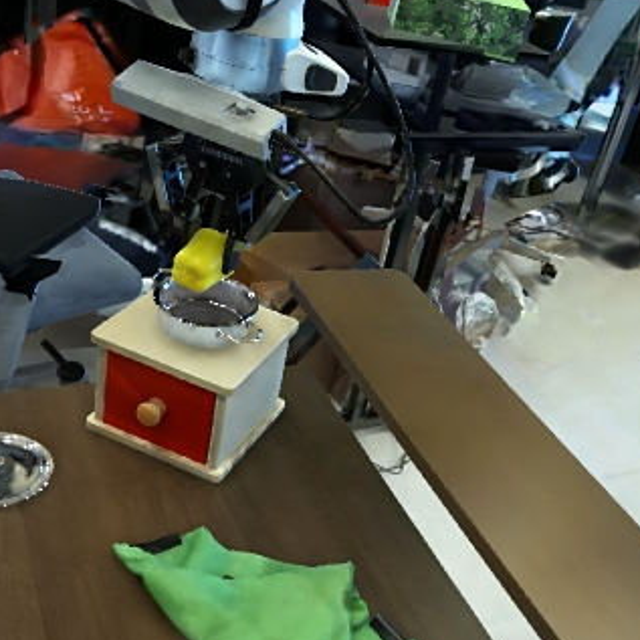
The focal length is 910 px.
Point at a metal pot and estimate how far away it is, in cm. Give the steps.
Pixel: (190, 315)
Edges: (157, 307), (257, 307)
Size in pixels = 257 - 157 = 100 px
True size ≈ 9.4 cm
Distance from the camera = focal length * true size / size in pixels = 910 * 9.4 / 100 = 85.5 cm
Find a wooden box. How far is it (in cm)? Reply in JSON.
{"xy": [164, 418], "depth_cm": 85.7}
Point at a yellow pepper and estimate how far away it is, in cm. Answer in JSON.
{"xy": [202, 253], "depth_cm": 82.2}
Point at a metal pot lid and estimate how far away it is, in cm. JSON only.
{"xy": [21, 463], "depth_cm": 82.1}
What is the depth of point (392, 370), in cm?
87.1
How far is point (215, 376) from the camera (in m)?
0.822
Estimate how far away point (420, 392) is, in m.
0.849
